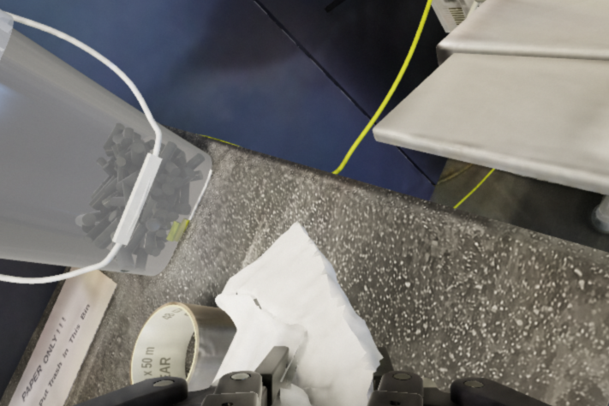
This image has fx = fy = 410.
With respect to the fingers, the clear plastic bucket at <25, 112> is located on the left.
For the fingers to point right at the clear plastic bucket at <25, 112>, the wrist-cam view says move up.
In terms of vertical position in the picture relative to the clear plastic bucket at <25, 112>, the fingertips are further down.
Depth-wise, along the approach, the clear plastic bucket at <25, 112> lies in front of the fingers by 14 centimeters.
